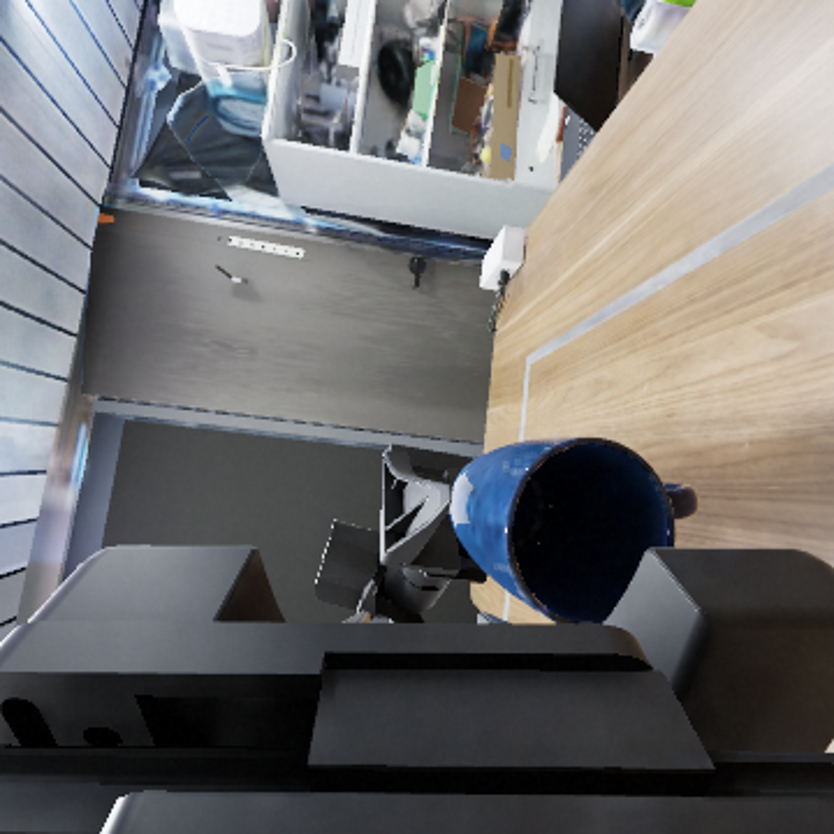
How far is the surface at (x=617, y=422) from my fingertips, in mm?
400 millimeters
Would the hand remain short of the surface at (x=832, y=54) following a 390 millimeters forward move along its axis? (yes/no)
no
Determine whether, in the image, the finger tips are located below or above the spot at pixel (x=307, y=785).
above
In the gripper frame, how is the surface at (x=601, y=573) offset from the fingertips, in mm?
96 millimeters right, 45 millimeters down and 69 millimeters forward
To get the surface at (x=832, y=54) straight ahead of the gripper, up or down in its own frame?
up
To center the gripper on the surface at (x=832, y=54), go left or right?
right
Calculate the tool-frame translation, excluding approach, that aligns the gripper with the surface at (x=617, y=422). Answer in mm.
218 millimeters right and 82 millimeters down
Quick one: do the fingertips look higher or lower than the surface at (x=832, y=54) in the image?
lower
